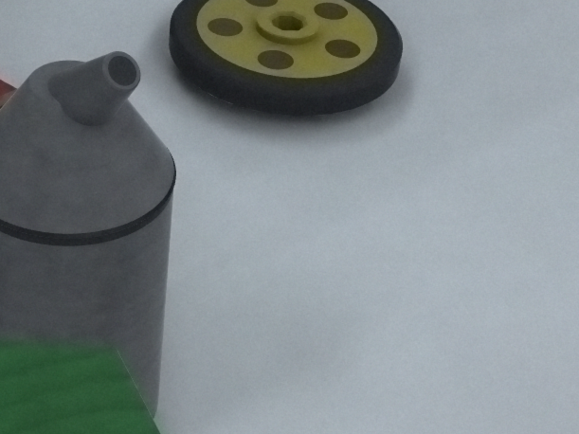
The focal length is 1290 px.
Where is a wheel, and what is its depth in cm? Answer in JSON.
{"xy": [253, 29], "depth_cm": 43.8}
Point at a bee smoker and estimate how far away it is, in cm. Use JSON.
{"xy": [74, 156], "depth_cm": 24.9}
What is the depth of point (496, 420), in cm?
32.1
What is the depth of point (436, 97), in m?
0.439
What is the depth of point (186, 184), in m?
0.388
